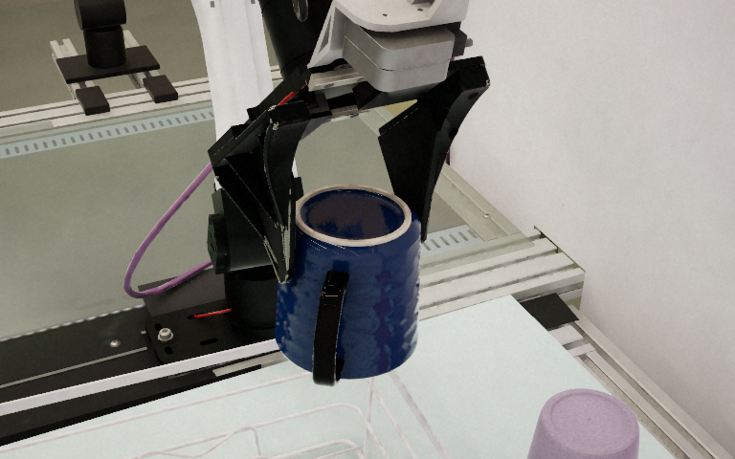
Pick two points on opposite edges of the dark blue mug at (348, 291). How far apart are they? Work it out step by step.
Real size ~ 11.9 cm
Endpoints: (344, 379), (353, 184)
Size in pixels = sqrt((353 - 344)**2 + (379 - 184)**2) = 195 px
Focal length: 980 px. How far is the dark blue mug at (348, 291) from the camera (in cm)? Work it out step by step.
Depth = focal length * real size / size in pixels = 980 * 11.9 / 195 = 59.8 cm
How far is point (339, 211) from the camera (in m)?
0.582
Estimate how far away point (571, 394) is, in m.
0.626
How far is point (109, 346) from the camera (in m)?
0.858
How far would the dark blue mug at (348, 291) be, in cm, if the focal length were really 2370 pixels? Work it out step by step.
Depth = focal length * real size / size in pixels = 2370 * 11.9 / 195 = 144.6 cm
